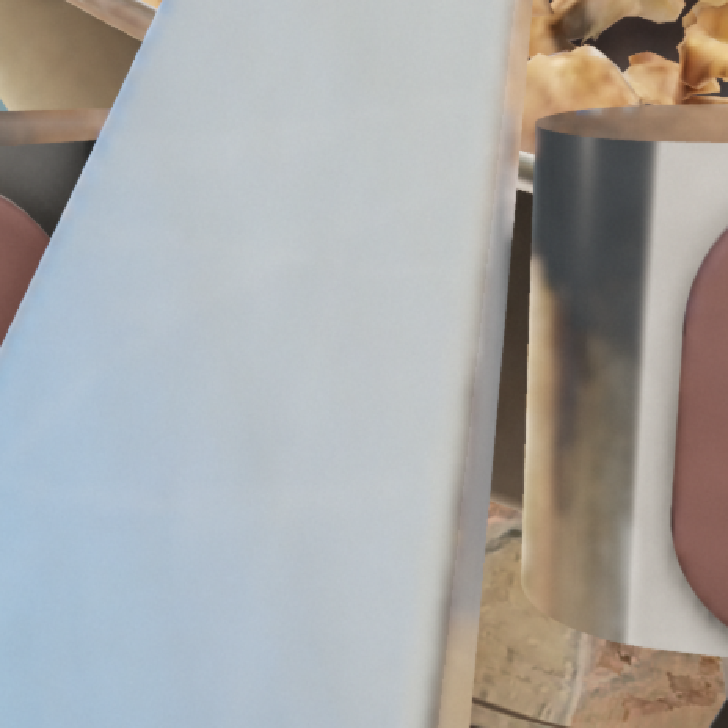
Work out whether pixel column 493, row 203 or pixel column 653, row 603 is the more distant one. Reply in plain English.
Of the pair pixel column 493, row 203 and pixel column 653, row 603, the one farther out is pixel column 653, row 603.
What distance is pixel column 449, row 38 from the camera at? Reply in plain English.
From the look of it, pixel column 449, row 38 is 3.2 inches from the camera.
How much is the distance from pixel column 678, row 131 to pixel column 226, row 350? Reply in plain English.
Between pixel column 678, row 131 and pixel column 226, row 350, the distance is 1.6 inches.
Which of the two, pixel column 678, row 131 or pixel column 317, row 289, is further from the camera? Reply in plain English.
Of the two, pixel column 678, row 131 and pixel column 317, row 289, the farther is pixel column 678, row 131.
